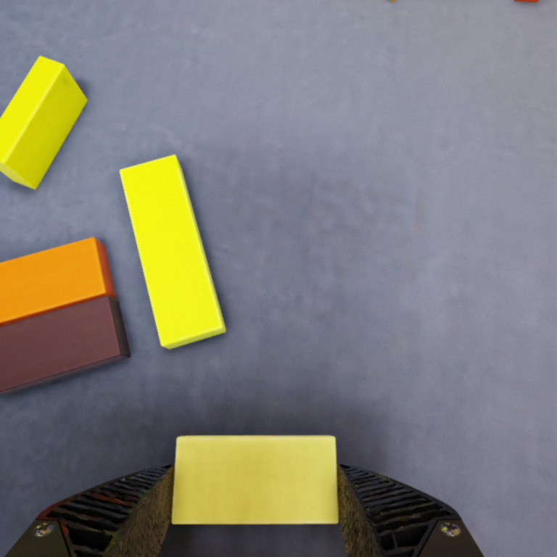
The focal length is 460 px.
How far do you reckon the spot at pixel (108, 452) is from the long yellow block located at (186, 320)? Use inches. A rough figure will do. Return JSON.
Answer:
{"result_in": 3}
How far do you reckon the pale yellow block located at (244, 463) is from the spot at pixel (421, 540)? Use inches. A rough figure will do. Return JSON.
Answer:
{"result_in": 3}
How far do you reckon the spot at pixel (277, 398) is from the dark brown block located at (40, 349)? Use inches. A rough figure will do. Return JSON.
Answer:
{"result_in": 4}
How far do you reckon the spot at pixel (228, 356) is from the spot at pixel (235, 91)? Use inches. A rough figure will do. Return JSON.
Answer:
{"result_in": 6}
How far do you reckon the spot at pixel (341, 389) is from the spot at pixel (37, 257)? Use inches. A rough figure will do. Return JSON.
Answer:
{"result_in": 6}
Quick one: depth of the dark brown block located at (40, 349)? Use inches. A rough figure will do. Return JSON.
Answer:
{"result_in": 8}
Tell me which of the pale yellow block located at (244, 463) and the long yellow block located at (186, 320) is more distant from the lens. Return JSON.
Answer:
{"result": "long yellow block"}
